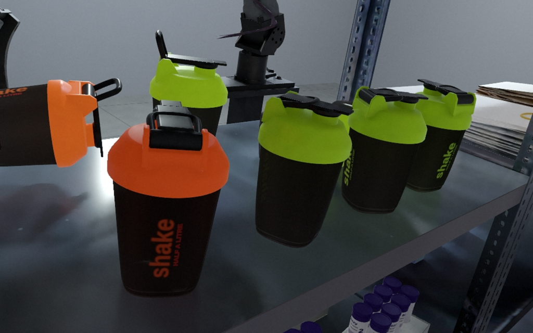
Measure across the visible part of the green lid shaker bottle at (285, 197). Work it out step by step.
Physical size ~ 7.0 cm
Edges: (256, 192), (328, 206)
Size in pixels = sqrt((328 - 256)**2 + (206 - 192)**2) = 73 px
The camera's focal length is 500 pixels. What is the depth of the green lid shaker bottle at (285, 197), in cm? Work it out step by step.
Distance from the camera = focal length * physical size / size in pixels = 500 * 7.0 / 73 = 47.9 cm
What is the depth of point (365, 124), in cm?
52.9
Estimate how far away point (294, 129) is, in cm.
42.8
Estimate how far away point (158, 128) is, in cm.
32.3
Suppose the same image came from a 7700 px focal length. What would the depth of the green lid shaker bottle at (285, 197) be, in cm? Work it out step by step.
Distance from the camera = focal length * physical size / size in pixels = 7700 * 7.0 / 73 = 738.4 cm
